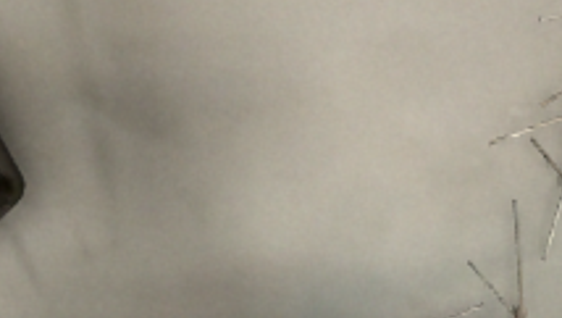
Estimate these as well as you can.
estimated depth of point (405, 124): 15.3 centimeters.
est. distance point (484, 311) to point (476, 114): 4.4 centimeters.
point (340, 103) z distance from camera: 15.0 centimeters.
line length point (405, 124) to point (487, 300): 4.5 centimeters.
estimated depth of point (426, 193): 15.8 centimeters.
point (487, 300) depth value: 16.7 centimeters.
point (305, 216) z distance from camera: 15.7 centimeters.
